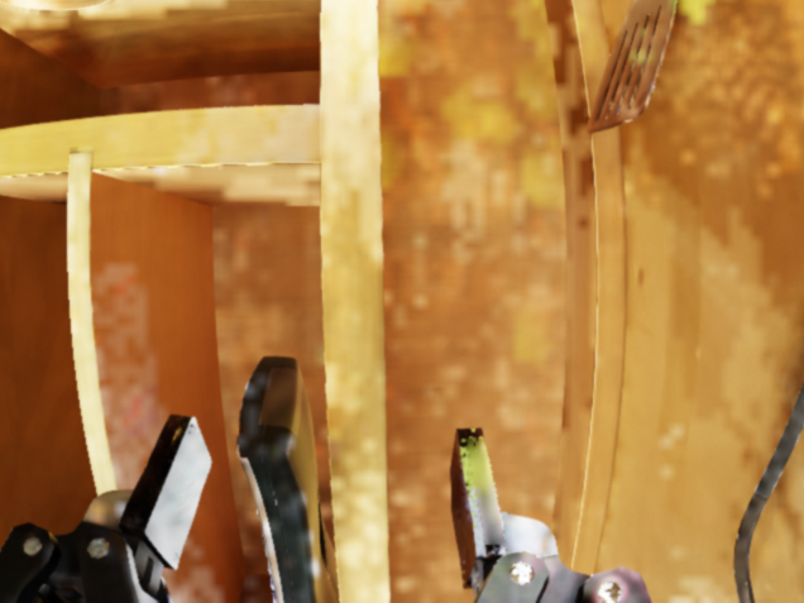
Looking down the gripper's axis, the fingertips are behind the spatula at (640,52) by 11.4 centimetres.
Counting only the direction the gripper points, point (249,156) is ahead of the jaw tips by 4.1 centimetres.
In the gripper's frame, the spatula at (640,52) sits relative to its pointing line, up or down, at 9.5 centimetres up.
